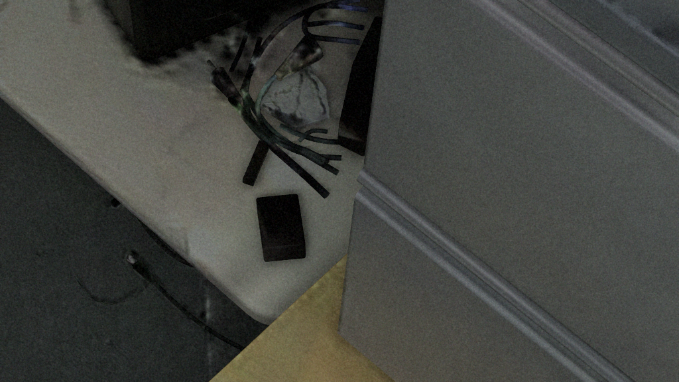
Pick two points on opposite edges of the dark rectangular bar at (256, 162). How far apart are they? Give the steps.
Real size: about 5.0 cm
Edges: (247, 184), (264, 143)
Size in the image = sqrt((264 - 247)^2 + (184 - 143)^2) = 44 px
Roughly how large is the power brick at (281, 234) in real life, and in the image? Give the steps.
Real size: about 6.8 cm
Edges: (276, 195), (285, 259)
Size in the image = sqrt((285 - 276)^2 + (259 - 195)^2) = 65 px
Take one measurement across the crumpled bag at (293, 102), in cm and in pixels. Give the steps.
Real size: about 7.2 cm
Edges: (268, 113), (326, 89)
Size in the image = sqrt((326 - 268)^2 + (113 - 89)^2) = 63 px
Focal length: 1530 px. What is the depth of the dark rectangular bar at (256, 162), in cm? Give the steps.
Distance from the camera = focal length * real size / size in the image = 1530 * 5.0 / 44 = 173.9 cm
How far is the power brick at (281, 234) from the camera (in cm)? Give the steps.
Distance from the camera = focal length * real size / size in the image = 1530 * 6.8 / 65 = 160.1 cm
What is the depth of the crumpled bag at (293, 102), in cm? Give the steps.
Distance from the camera = focal length * real size / size in the image = 1530 * 7.2 / 63 = 174.9 cm
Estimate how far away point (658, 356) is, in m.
0.959
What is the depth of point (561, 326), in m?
1.026
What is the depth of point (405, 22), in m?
0.889
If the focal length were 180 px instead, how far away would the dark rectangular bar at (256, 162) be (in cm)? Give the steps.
Distance from the camera = focal length * real size / size in the image = 180 * 5.0 / 44 = 20.5 cm
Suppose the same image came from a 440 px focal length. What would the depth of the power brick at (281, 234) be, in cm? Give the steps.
Distance from the camera = focal length * real size / size in the image = 440 * 6.8 / 65 = 46.0 cm
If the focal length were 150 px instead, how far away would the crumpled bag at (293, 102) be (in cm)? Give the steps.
Distance from the camera = focal length * real size / size in the image = 150 * 7.2 / 63 = 17.1 cm
